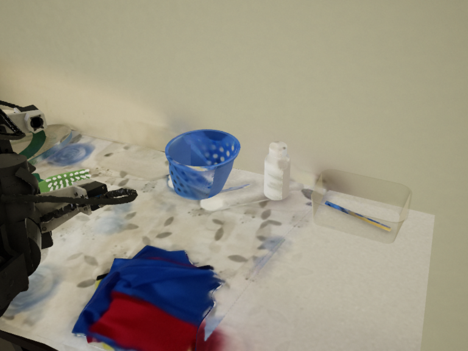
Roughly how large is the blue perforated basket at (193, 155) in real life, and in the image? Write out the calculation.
Actual span ≈ 12.7 cm
Opposite edges: (169, 171), (237, 156)
Span in pixels = √((237 − 169)² + (171 − 156)²) = 70 px
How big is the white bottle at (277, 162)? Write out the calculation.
Actual span ≈ 10.9 cm
Opposite edges: (276, 200), (278, 141)
Span in pixels = √((278 − 276)² + (200 − 141)²) = 59 px
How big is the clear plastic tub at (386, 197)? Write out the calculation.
Actual span ≈ 15.7 cm
Opposite edges: (310, 192), (408, 217)
Span in pixels = √((408 − 310)² + (217 − 192)²) = 101 px
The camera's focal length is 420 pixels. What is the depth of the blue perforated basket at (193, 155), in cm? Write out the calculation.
Depth = focal length × actual span ÷ span in pixels = 420 × 12.7 ÷ 70 = 76.2 cm
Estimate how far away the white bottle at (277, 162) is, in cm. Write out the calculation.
Depth = focal length × actual span ÷ span in pixels = 420 × 10.9 ÷ 59 = 77.6 cm
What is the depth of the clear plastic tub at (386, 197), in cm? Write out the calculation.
Depth = focal length × actual span ÷ span in pixels = 420 × 15.7 ÷ 101 = 65.3 cm
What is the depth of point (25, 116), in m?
0.708
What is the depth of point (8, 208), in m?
0.409
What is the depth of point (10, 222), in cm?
41.4
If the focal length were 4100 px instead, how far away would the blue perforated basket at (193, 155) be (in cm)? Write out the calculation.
Depth = focal length × actual span ÷ span in pixels = 4100 × 12.7 ÷ 70 = 743.9 cm
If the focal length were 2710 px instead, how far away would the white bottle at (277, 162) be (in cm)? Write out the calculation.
Depth = focal length × actual span ÷ span in pixels = 2710 × 10.9 ÷ 59 = 500.7 cm
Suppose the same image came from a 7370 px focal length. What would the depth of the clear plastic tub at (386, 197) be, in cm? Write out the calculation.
Depth = focal length × actual span ÷ span in pixels = 7370 × 15.7 ÷ 101 = 1145.6 cm
